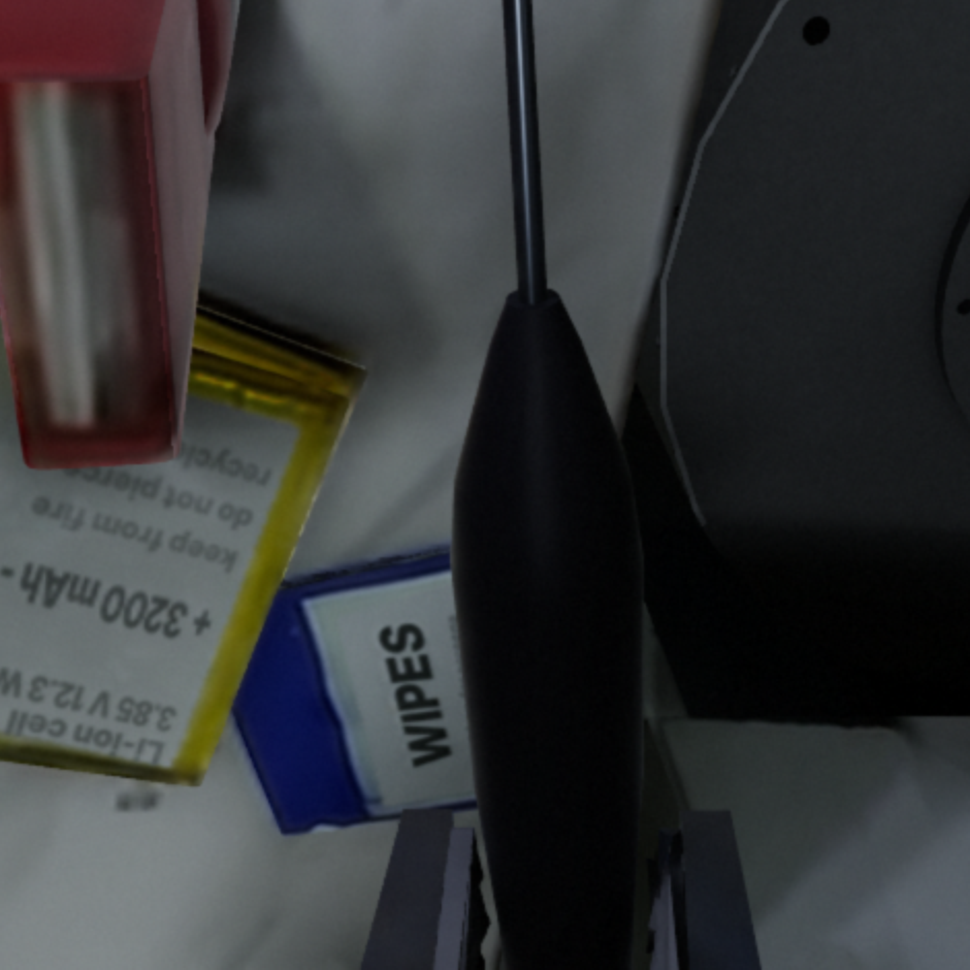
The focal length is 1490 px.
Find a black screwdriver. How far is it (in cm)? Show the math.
Position in the image: (541, 508)
Endpoints: (454, 474), (631, 474)
Size in the image = 631 − 454 = 177 px
Physical size ≈ 1.3 cm
Distance = focal length × physical size ÷ size in the image = 1490 × 1.3 ÷ 177 = 10.9 cm
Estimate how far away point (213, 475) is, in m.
0.222
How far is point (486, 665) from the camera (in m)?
0.109
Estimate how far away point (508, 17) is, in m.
0.089
